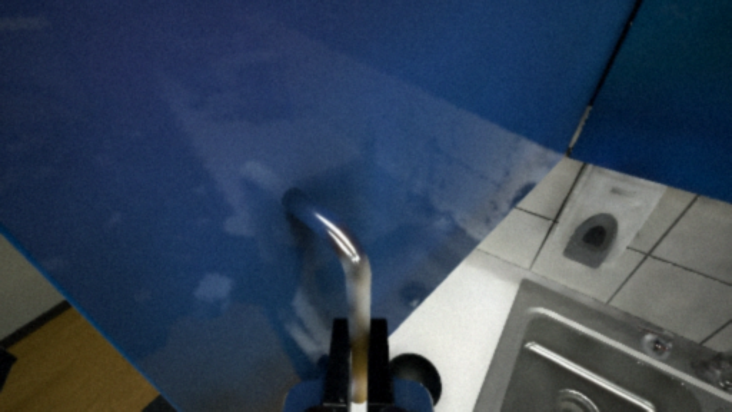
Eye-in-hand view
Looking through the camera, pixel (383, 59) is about 9.6 cm away.
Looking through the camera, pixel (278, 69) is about 7.3 cm away.
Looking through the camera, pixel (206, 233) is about 8.0 cm away.
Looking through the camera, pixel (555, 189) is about 80.6 cm away.
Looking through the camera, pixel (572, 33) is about 20.9 cm away.
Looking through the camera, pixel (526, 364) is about 90.1 cm away.
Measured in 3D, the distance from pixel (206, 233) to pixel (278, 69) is 4.2 cm.
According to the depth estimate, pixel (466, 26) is 11.9 cm from the camera.
